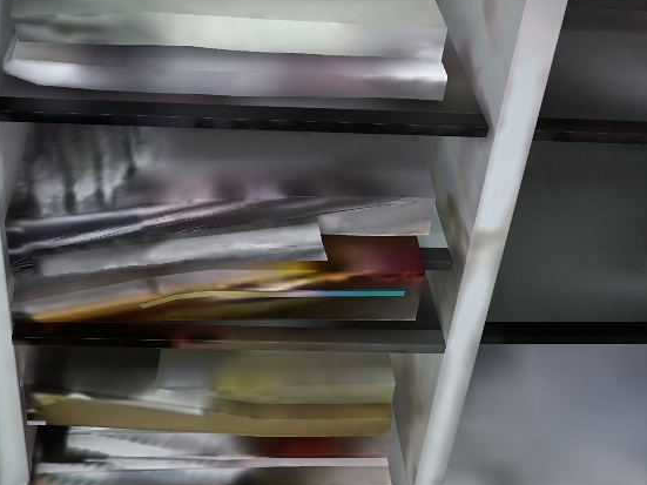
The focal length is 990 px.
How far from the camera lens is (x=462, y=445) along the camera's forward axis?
0.660m

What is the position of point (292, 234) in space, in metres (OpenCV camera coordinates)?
(-0.015, -0.004, 0.493)

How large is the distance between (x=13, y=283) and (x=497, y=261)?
0.816 ft

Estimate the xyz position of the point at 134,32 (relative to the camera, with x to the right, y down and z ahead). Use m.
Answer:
(-0.089, -0.099, 0.464)

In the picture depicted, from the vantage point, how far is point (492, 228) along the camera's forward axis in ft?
1.621

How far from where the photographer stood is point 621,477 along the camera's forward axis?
2.137 ft

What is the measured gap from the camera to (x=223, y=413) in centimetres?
57.3

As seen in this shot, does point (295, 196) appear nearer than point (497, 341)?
Yes

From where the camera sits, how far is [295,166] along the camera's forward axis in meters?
0.508

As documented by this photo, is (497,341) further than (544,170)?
No

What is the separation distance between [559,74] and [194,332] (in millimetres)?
236

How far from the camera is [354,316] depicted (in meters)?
0.528

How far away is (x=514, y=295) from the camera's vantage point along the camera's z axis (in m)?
0.582

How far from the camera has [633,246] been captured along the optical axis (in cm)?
63.2

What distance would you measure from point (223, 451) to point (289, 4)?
0.887ft

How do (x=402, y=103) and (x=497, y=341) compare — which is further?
(x=497, y=341)

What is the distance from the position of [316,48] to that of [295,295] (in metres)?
0.127
